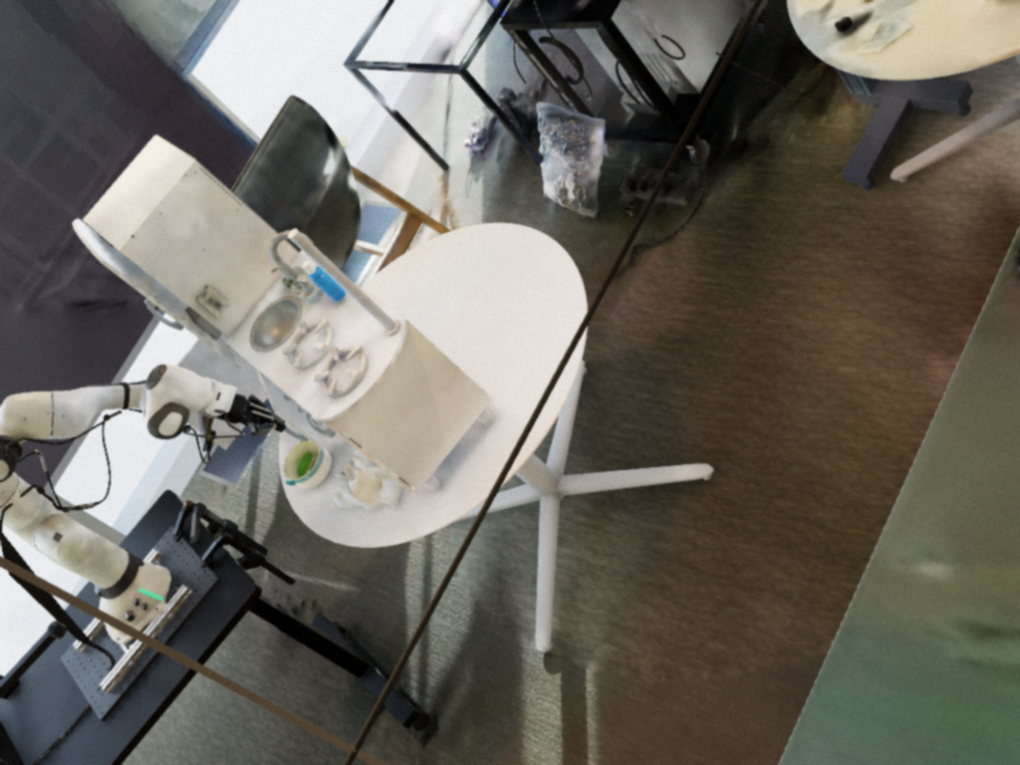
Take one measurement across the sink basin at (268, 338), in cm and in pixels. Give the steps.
Real span ≈ 16.5 cm
Edges: (252, 348), (299, 300)
Span in pixels = √((299 - 252)² + (348 - 300)²) = 67 px
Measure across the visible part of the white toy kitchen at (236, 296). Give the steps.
Real span ≈ 104.8 cm
Edges: (106, 192), (442, 461)
Span in pixels = √((442 - 106)² + (461 - 192)²) = 430 px
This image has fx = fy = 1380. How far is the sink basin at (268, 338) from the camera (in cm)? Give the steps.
Depth = focal length × real span / span in pixels = 1380 × 16.5 / 67 = 339.9 cm
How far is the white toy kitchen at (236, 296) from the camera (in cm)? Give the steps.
Depth = focal length × real span / span in pixels = 1380 × 104.8 / 430 = 336.3 cm
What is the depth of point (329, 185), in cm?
472.5
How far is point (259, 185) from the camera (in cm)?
440.8
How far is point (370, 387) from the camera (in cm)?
305.6
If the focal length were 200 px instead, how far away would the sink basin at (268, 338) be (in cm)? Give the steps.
Depth = focal length × real span / span in pixels = 200 × 16.5 / 67 = 49.3 cm
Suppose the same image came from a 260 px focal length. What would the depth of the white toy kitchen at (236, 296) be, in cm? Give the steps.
Depth = focal length × real span / span in pixels = 260 × 104.8 / 430 = 63.4 cm
